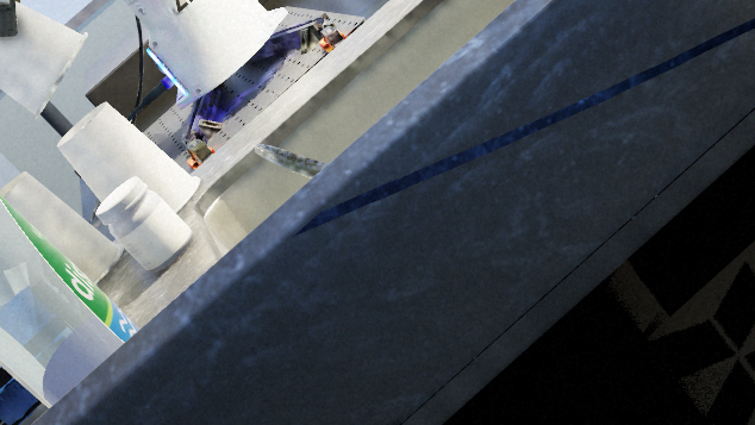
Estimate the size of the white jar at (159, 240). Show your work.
Real span ~ 5.3 cm
Edge pixels: (129, 209), (176, 258)
Apparent span = sqrt((176 - 129)**2 + (258 - 209)**2) = 68 px
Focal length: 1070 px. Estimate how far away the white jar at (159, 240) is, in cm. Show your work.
Distance = focal length * real span / apparent span = 1070 * 5.3 / 68 = 83.4 cm
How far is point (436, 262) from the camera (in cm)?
43.7
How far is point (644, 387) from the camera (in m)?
0.478
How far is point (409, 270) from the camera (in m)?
0.435
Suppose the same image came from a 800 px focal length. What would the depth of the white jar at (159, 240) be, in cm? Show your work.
Distance = focal length * real span / apparent span = 800 * 5.3 / 68 = 62.4 cm
